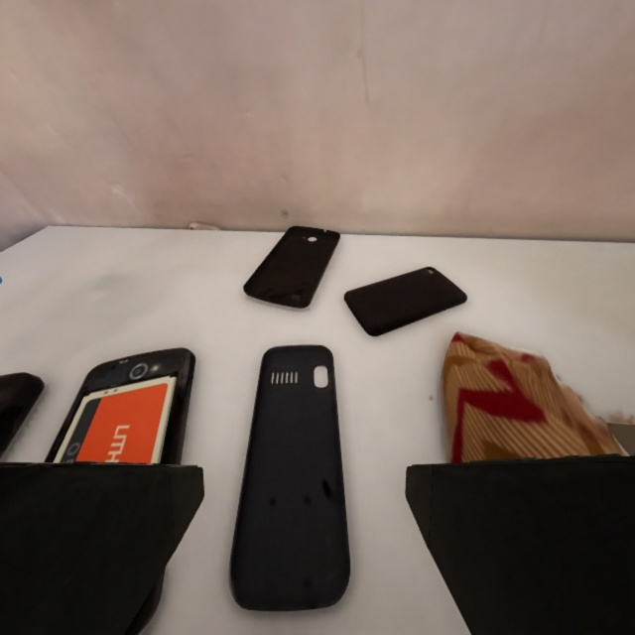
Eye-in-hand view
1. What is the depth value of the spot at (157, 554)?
1.9 inches
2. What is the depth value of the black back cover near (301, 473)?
4.2 inches
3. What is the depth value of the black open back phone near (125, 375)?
5.2 inches
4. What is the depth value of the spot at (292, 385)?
5.4 inches
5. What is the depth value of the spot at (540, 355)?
5.3 inches
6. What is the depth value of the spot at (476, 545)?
1.5 inches
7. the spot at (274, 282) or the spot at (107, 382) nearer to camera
The spot at (107, 382)
